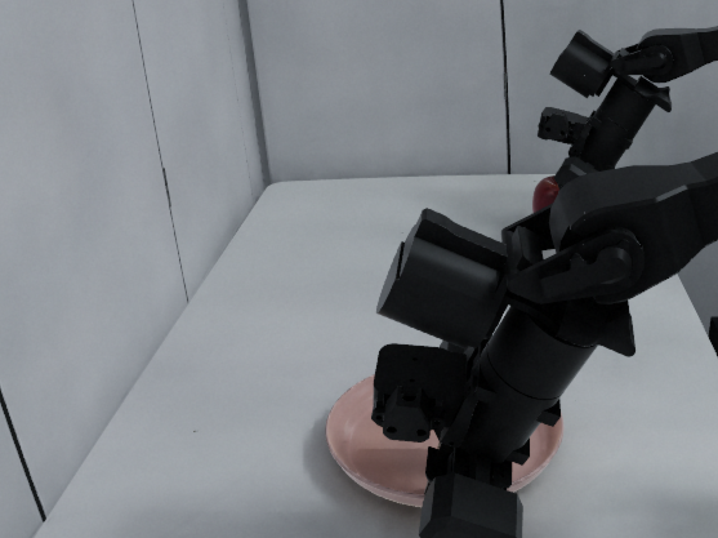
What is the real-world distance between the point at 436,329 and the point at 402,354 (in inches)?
2.73

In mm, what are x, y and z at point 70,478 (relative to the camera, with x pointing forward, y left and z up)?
(670, 251, -182)

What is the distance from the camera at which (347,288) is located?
98.9 centimetres

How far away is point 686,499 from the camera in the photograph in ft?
1.951

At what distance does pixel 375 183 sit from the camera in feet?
4.418

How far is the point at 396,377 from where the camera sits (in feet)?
1.683

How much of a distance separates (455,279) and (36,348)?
1.190ft

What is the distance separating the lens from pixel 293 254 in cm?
109.8

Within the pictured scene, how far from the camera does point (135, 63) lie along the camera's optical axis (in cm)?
84.2

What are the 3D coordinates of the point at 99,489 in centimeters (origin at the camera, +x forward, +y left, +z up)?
(65.8, 21.9, -18.7)

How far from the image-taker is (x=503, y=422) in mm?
496

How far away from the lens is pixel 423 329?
0.472 metres

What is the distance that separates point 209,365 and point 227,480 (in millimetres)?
200

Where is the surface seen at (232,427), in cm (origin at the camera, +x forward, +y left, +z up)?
(73.5, 11.5, -14.5)

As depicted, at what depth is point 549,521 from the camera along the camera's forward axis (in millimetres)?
589
